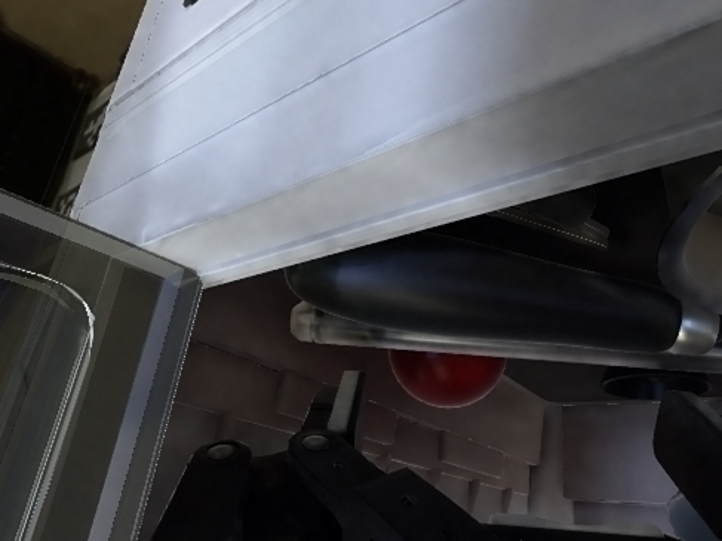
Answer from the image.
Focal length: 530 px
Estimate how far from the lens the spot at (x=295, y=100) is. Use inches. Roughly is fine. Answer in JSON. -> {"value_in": 3}
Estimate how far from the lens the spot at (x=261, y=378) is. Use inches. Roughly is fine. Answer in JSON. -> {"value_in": 6}
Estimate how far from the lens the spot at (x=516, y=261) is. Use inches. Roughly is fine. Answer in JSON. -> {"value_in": 5}
